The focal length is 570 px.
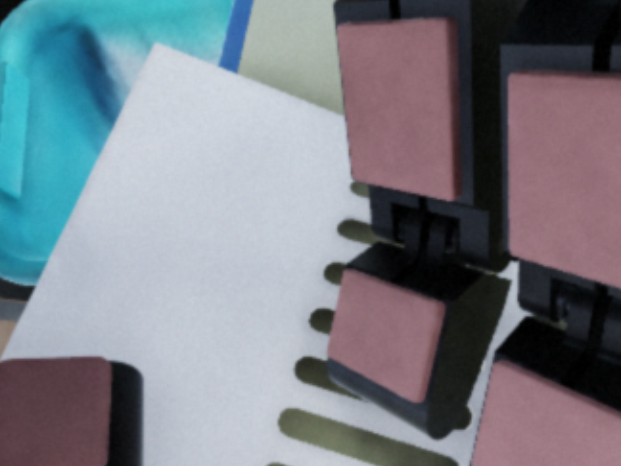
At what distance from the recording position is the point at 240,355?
0.133 m

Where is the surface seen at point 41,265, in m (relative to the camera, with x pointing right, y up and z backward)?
(-0.105, -0.013, -0.222)

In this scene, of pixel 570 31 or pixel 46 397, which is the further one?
pixel 46 397

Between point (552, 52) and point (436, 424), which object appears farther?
point (436, 424)

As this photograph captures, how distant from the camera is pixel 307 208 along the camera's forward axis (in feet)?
0.477

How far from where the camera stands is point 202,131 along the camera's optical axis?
0.511 feet

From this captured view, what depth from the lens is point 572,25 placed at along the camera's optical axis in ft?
0.241

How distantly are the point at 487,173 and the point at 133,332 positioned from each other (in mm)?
90

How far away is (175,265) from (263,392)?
0.038 metres

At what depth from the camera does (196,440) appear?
12.7 cm

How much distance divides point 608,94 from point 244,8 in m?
0.129

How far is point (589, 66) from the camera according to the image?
71 mm

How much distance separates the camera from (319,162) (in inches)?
5.90

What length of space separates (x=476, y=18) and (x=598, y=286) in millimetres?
47

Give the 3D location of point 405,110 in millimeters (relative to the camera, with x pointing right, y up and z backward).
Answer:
(16, 20, -94)

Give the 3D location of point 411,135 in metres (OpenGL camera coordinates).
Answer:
(0.017, 0.016, -0.095)

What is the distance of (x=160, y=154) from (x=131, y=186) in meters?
0.012

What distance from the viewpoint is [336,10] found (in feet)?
0.330

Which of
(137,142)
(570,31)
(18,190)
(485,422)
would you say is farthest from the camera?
(18,190)

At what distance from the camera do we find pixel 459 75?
0.087 metres

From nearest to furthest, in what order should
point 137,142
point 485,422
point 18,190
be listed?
point 485,422, point 137,142, point 18,190

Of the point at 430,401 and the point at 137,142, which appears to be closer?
the point at 430,401
